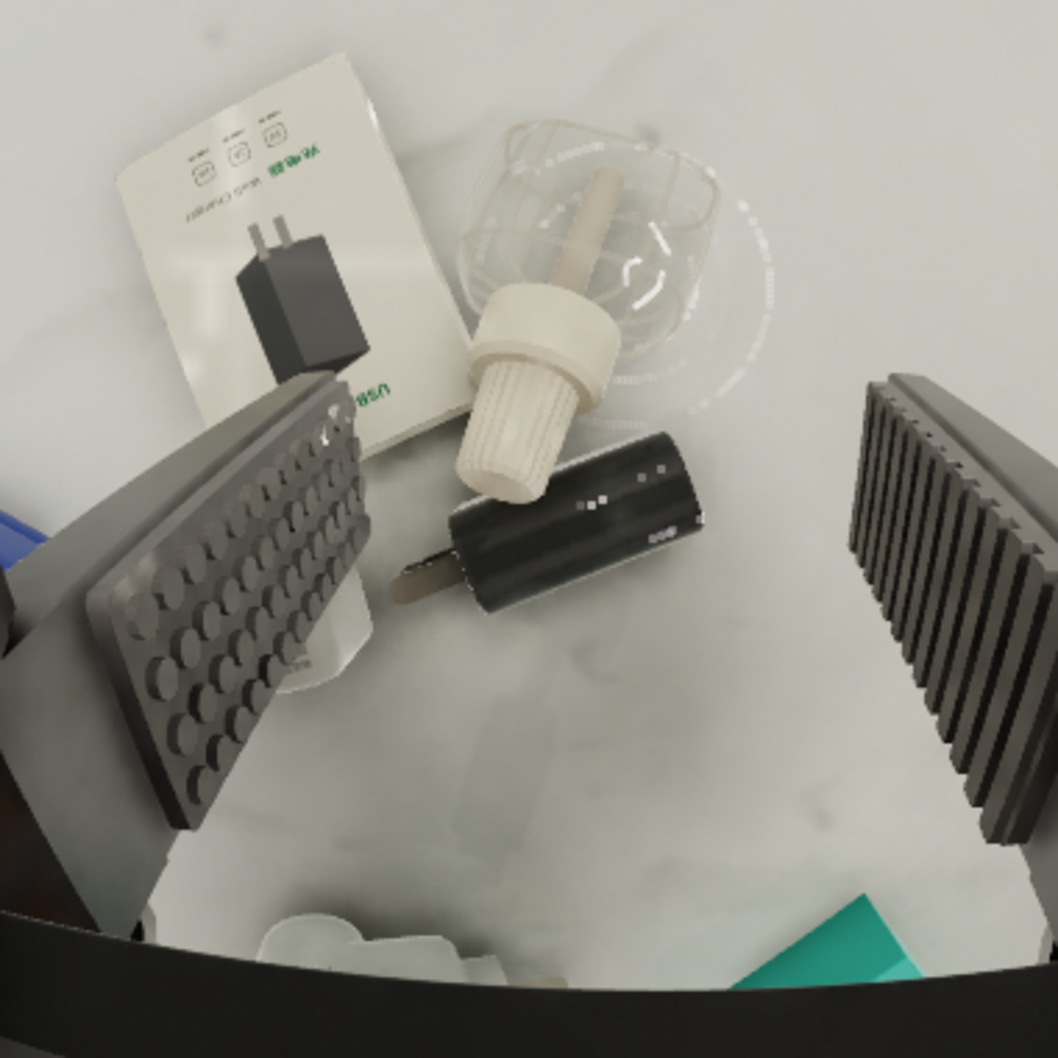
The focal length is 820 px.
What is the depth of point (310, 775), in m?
0.18
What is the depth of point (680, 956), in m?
0.20
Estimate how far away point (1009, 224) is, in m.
0.17
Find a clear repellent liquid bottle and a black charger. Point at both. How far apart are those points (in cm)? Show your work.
Clear repellent liquid bottle: at (644, 226), depth ≈ 13.2 cm
Black charger: at (599, 491), depth ≈ 13.9 cm
Gap in the image plane ≈ 4.7 cm
Depth gap = 13.9 - 13.2 = 0.7 cm
Distance = √(gap in the image plane² + depth gap²) = √(4.7² + 0.7²) = 4.8 cm
